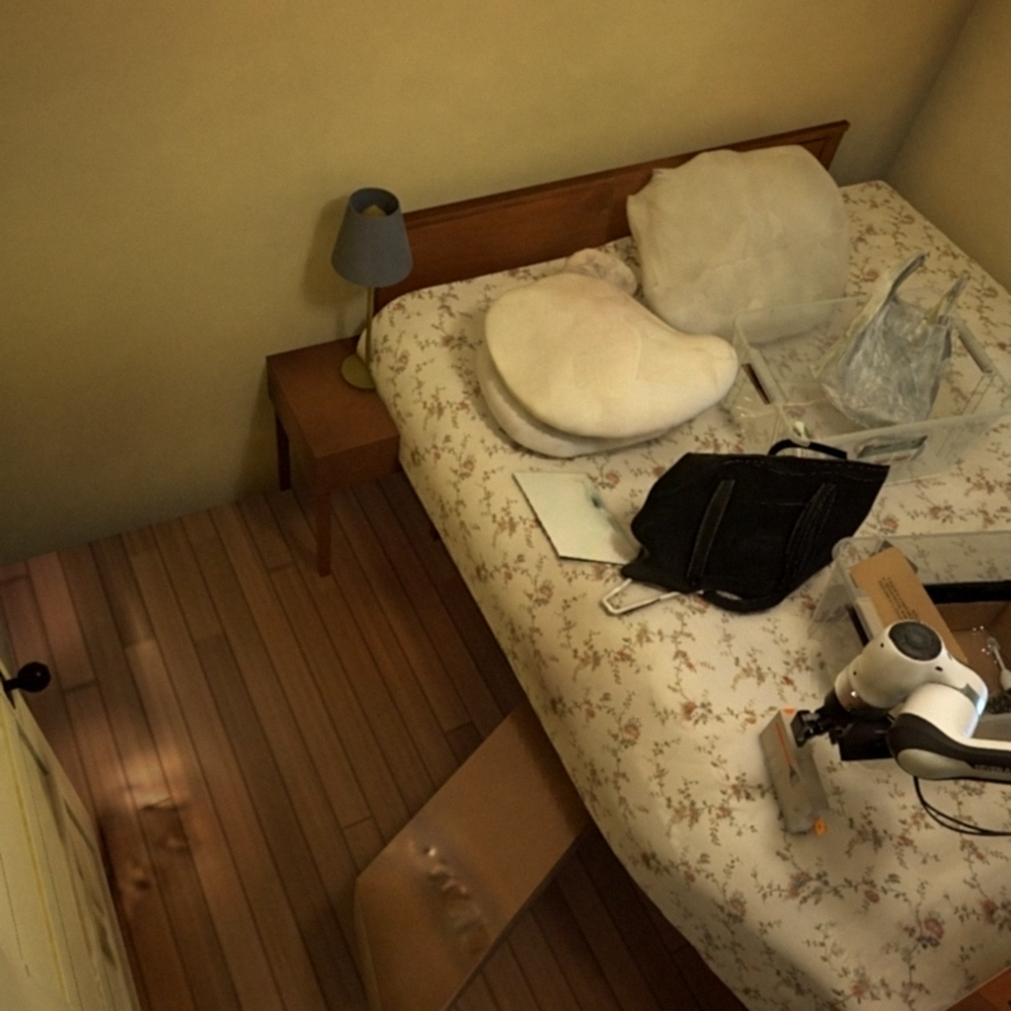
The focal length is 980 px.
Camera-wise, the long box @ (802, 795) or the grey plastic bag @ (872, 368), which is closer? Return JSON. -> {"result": "long box"}
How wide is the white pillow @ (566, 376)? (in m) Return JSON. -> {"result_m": 0.49}
